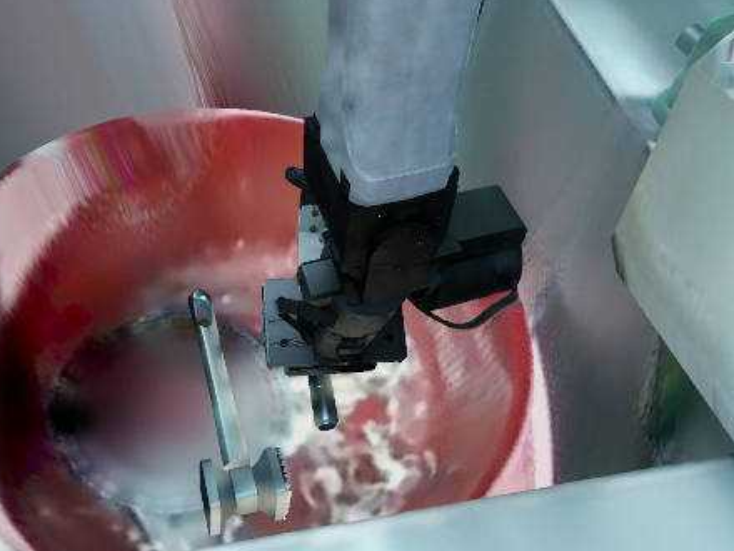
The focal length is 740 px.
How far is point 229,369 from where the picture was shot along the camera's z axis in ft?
2.144

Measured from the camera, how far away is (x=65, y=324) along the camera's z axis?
62.6 centimetres

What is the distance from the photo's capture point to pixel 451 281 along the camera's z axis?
0.441 metres

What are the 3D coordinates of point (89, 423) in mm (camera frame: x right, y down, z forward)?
(-226, 120, 597)

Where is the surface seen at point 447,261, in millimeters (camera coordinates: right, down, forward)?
(46, -8, 422)

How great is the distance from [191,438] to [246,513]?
8.6 centimetres

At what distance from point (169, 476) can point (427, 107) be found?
39.7 centimetres

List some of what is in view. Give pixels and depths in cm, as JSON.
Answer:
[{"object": "long handled utensil", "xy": [242, 486], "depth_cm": 54.7}]

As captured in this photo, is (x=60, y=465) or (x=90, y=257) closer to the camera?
(x=60, y=465)

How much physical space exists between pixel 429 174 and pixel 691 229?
0.385 feet

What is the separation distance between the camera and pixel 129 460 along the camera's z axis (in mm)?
584

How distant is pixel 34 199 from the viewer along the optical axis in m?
0.584

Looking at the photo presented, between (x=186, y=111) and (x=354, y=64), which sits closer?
(x=354, y=64)

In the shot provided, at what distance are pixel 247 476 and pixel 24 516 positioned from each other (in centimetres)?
15.3

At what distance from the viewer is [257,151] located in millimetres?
674

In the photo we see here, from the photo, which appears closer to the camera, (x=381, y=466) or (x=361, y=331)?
(x=361, y=331)

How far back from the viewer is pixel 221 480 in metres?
0.545

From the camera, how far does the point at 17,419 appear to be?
1.826ft
